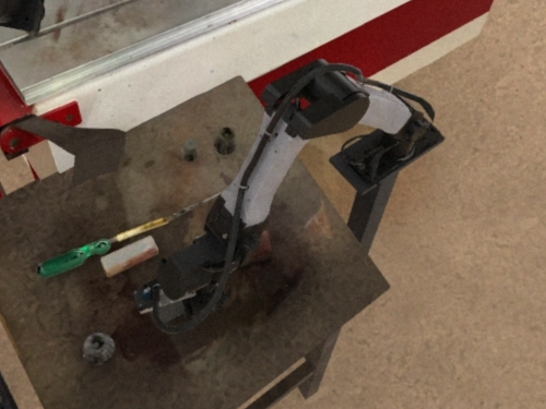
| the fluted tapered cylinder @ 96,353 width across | 0.056m |
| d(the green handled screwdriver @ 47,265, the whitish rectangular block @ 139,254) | 0.151m |
